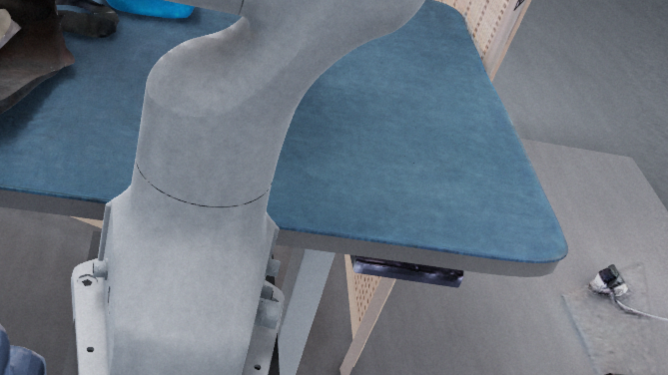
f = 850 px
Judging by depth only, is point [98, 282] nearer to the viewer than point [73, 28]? Yes.
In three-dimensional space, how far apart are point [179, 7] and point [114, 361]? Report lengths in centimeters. 67.0
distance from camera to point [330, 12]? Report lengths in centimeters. 55.2
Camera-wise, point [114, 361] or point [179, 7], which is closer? point [114, 361]
